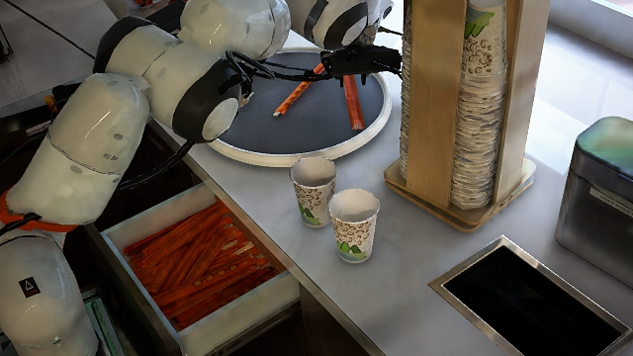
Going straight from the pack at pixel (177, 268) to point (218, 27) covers 0.66 metres.
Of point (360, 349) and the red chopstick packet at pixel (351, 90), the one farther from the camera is the red chopstick packet at pixel (351, 90).
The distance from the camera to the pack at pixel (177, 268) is 1.45 metres.
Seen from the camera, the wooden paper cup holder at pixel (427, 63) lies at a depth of 1.16 metres.
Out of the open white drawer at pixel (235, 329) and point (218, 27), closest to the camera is point (218, 27).
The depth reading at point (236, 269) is 1.45 metres.
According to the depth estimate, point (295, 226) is 1.35 metres from the camera.
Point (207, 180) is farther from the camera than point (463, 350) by 0.38 metres.
